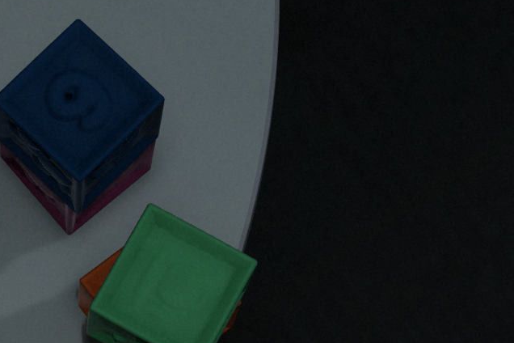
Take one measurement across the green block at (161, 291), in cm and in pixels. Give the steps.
Physical size ≈ 5.5 cm
Edge pixels: (113, 264), (225, 327)
Size in the image = √((225 - 113)² + (327 - 264)²) = 129 px
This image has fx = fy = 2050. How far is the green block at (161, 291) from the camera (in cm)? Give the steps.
Depth = focal length · physical size / size in the image = 2050 · 5.5 / 129 = 87.4 cm
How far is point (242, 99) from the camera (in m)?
1.017
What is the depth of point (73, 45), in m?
0.912
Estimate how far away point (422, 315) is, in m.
1.749
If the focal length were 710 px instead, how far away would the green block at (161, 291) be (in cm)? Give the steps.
Depth = focal length · physical size / size in the image = 710 · 5.5 / 129 = 30.3 cm
